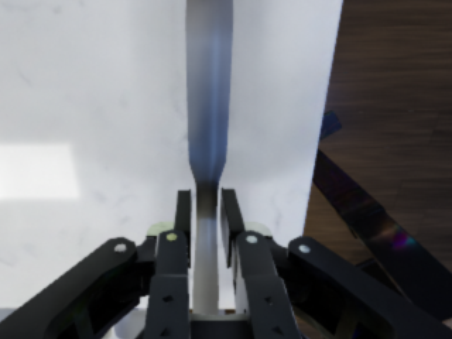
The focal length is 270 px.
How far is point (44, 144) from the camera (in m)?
0.163
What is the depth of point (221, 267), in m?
0.198
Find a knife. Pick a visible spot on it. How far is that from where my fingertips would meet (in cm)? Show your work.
Where the fingertips would meet: at (206, 204), depth ≈ 15.0 cm
Knife: at (201, 20), depth ≈ 11.2 cm
Forward = object depth − fingertip depth = 11.2 − 15.0 = -3.8 cm
Right of the fingertips ≈ -0.4 cm
Down from the fingertips ≈ -8.4 cm
Straight-line distance = √(forward² + right² + down²) = √((-3.8)² + (-0.4)² + (-8.4)²) = 9.2 cm
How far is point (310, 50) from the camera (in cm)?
14.0
